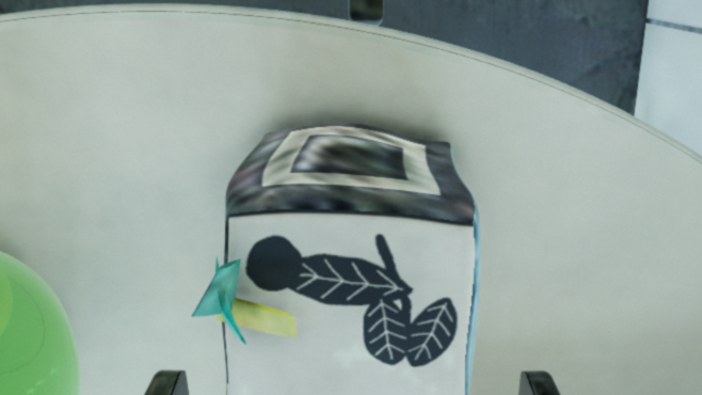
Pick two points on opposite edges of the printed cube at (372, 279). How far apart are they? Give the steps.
Real size ~ 7.7 cm
Endpoints: (215, 268), (479, 287)
Size in the image = sqrt((479 - 215)**2 + (287 - 268)**2) = 265 px
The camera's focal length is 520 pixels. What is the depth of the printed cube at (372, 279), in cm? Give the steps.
Depth = focal length * real size / size in the image = 520 * 7.7 / 265 = 15.1 cm
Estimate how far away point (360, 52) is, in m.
0.215
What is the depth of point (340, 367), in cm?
16.4
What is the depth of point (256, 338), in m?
0.161
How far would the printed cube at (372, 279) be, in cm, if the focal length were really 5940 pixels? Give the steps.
Depth = focal length * real size / size in the image = 5940 * 7.7 / 265 = 172.6 cm
